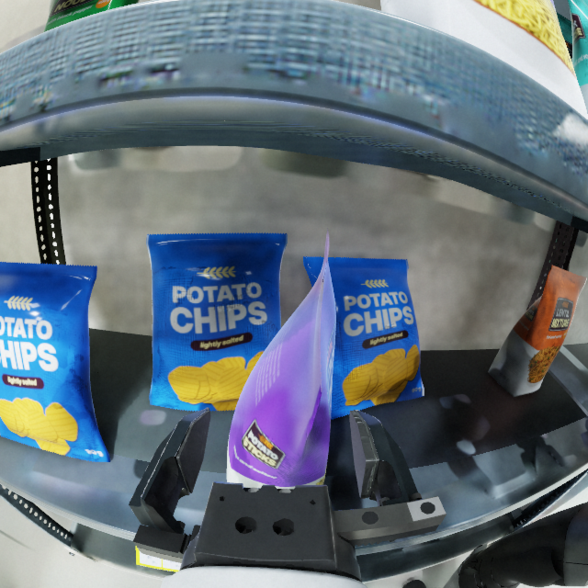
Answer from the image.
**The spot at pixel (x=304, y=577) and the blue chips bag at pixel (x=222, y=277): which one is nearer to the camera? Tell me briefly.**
Closer: the spot at pixel (x=304, y=577)

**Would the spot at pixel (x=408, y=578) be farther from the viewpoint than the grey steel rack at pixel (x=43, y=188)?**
Yep

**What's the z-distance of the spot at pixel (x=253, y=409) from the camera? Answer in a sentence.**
Its depth is about 7.4 in.

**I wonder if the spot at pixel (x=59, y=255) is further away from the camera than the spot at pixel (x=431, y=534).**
Yep

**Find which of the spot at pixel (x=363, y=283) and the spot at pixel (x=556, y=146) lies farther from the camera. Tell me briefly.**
Looks like the spot at pixel (x=363, y=283).

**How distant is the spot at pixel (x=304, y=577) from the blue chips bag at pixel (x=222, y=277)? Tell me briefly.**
Looks like 13.5 in.

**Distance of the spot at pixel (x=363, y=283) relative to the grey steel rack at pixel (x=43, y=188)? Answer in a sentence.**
I get 23.5 in.

